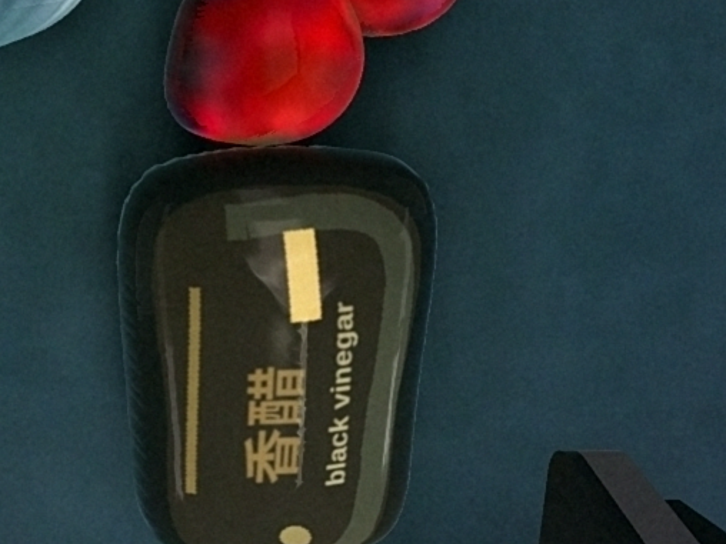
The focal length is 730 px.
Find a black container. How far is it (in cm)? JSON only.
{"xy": [322, 321], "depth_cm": 11.5}
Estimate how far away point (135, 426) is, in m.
0.129
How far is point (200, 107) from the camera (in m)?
0.111
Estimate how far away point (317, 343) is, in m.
0.116
